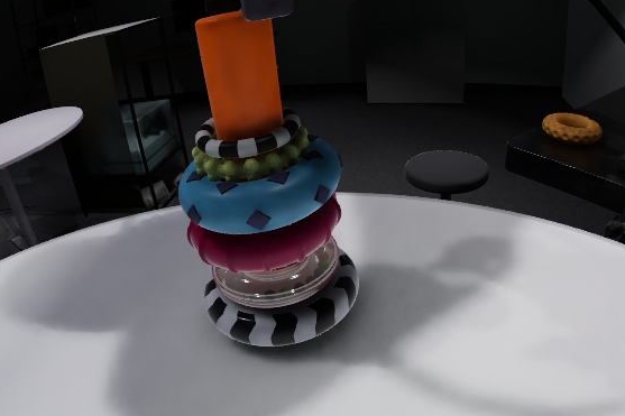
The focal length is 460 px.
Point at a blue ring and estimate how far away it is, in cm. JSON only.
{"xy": [249, 200], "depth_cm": 22.5}
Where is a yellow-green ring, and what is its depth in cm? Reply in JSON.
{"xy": [227, 172], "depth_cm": 23.1}
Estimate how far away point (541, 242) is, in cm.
36.2
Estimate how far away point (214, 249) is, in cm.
24.6
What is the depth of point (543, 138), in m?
0.602
